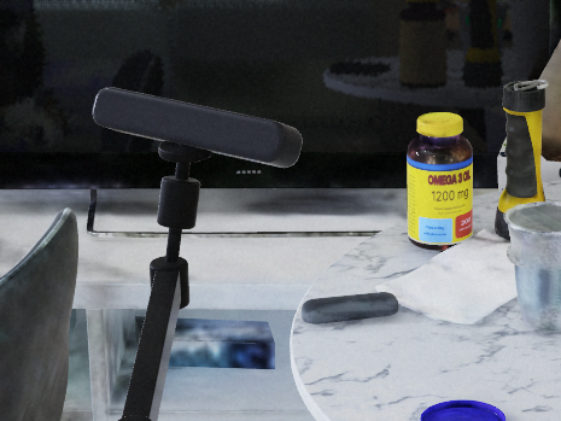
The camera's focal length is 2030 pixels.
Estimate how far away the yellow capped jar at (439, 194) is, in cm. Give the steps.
True size ≈ 14.1 cm
Endpoints: (439, 137), (439, 250)
Size in pixels = 250 - 137 = 113 px
Distance = focal length · true size / size in pixels = 2030 · 14.1 / 113 = 253.3 cm
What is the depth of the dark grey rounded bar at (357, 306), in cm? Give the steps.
True size ≈ 11.2 cm
Endpoints: (300, 312), (397, 303)
Size in pixels = √((397 - 300)² + (312 - 303)²) = 97 px
Distance = focal length · true size / size in pixels = 2030 · 11.2 / 97 = 234.4 cm
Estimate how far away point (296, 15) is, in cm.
293.0
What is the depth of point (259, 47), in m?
2.94
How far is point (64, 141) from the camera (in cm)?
296.6
